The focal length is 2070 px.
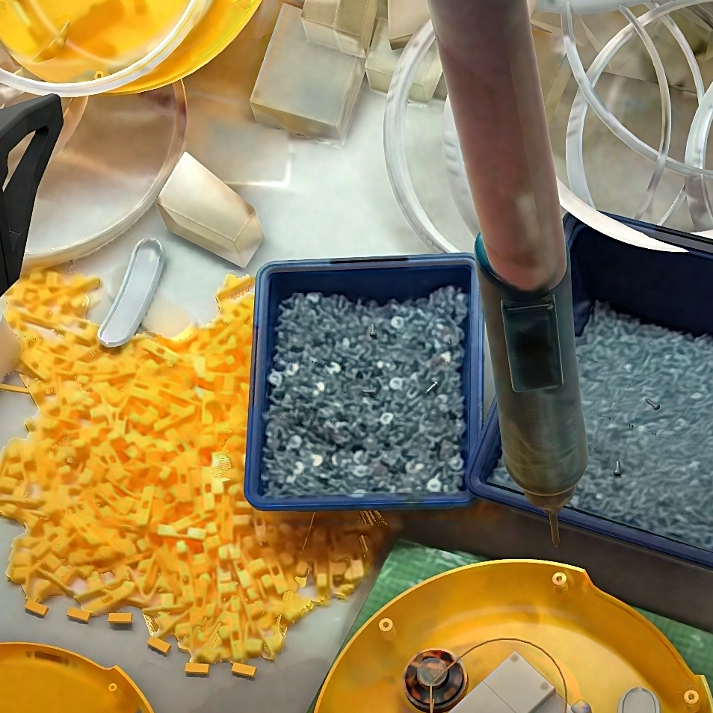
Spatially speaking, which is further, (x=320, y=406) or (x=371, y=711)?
(x=320, y=406)

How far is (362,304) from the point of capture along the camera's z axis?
3.645 feet

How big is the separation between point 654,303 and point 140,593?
31.0 cm

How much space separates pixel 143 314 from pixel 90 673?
218mm

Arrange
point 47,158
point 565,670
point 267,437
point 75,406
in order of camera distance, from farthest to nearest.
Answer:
1. point 75,406
2. point 267,437
3. point 565,670
4. point 47,158

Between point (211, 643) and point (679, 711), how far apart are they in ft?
0.787

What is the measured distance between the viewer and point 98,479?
3.668 ft

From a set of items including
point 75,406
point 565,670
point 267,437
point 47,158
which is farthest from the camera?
point 75,406

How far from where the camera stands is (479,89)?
0.630 metres

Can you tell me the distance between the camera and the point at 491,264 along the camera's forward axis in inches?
28.55

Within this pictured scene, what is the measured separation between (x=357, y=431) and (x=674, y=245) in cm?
18.8

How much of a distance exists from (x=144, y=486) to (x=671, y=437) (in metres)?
0.281

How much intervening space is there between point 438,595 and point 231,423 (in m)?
0.164

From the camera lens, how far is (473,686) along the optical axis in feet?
3.315

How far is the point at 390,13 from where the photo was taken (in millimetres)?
1194

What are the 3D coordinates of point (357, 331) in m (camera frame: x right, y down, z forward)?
(0.001, -0.013, 1.104)

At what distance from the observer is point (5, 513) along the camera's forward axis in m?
1.119

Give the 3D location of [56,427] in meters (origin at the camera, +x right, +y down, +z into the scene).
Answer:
(-0.165, 0.039, 1.141)

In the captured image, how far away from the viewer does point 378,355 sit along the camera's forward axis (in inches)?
43.11

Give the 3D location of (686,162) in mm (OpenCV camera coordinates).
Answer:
(174, -102, 1092)

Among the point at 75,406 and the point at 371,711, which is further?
the point at 75,406

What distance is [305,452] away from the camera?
42.30 inches

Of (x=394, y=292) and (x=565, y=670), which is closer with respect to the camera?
(x=565, y=670)
